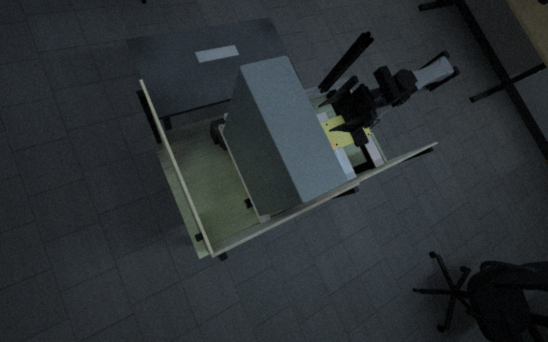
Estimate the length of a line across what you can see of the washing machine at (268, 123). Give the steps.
Actual span ≈ 37.4 cm
Opposite edges: (241, 65), (306, 202)
Span in the image = √((306 - 241)² + (202 - 65)²) = 152 px
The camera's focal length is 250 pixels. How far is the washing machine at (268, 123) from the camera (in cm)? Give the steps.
Distance from the camera = focal length × actual span / span in the image = 250 × 37.4 / 152 = 61.5 cm
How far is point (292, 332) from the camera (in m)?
1.782
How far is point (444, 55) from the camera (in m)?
0.807
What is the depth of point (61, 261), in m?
1.499
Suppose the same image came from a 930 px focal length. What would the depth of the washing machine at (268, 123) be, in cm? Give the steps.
Distance from the camera = focal length × actual span / span in the image = 930 × 37.4 / 152 = 228.8 cm
